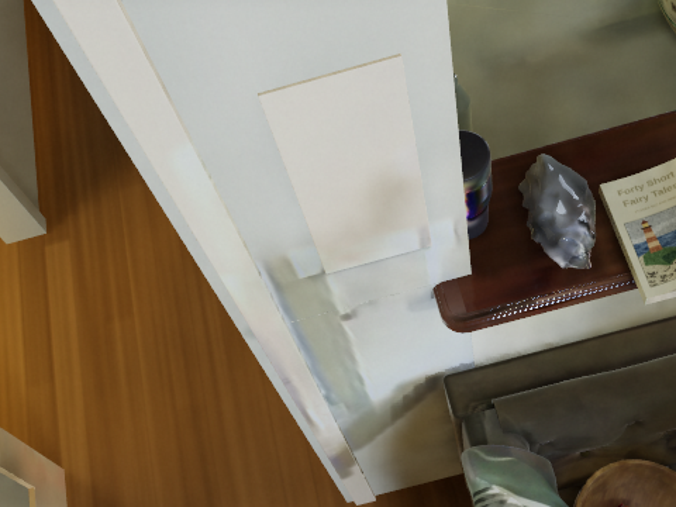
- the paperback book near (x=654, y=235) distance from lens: 4.8 ft
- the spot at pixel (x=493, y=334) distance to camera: 5.6 ft
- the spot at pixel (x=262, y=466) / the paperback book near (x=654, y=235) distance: 4.6 ft
